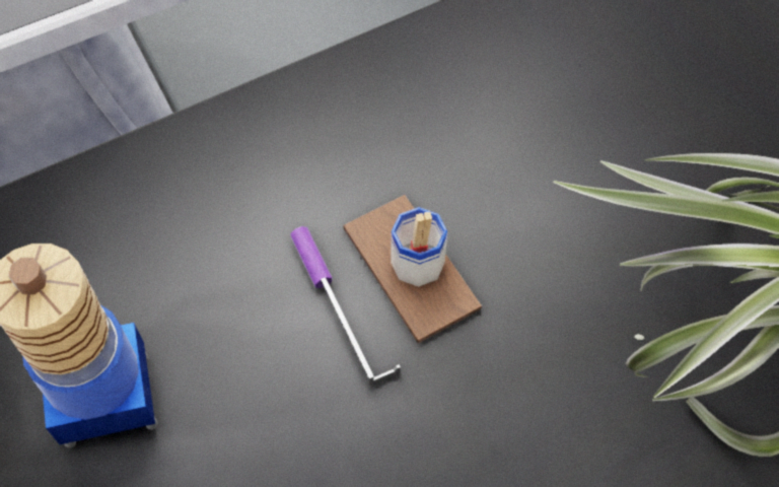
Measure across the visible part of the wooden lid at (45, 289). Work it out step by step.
Physical size ≈ 7.5 cm
Edge pixels: (45, 243), (45, 340)
Size in the image = 340 - 243 = 97 px
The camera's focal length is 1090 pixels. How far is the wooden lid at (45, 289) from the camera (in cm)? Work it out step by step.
Depth = focal length * physical size / size in the image = 1090 * 7.5 / 97 = 84.3 cm
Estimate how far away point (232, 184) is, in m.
1.158
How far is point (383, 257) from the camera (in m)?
1.106
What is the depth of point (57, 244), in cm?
112.3
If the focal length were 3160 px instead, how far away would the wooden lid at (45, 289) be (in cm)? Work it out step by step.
Depth = focal length * physical size / size in the image = 3160 * 7.5 / 97 = 244.3 cm
